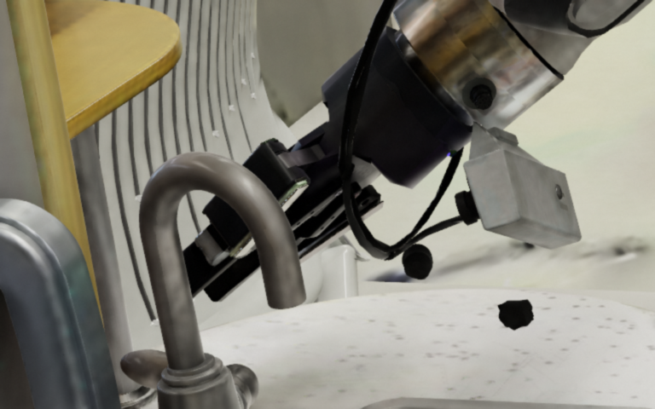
> The faucet located at (276,258) — depth, in centimeters?
Close to 116.7 centimetres.
> Which of pixel (14,324) and pixel (554,41) is at the front, depth-wise?
It's pixel (14,324).
> Would you say pixel (176,26) is behind pixel (29,216), depth-wise, from the camera's view? Yes or no?
Yes.
> how far the faucet located at (276,258) from pixel (624,12)
(Unit: centimeters)
It comes to 21.0 centimetres.
> depth of pixel (351,108)
(Unit: centimeters)
Around 120.6 centimetres.
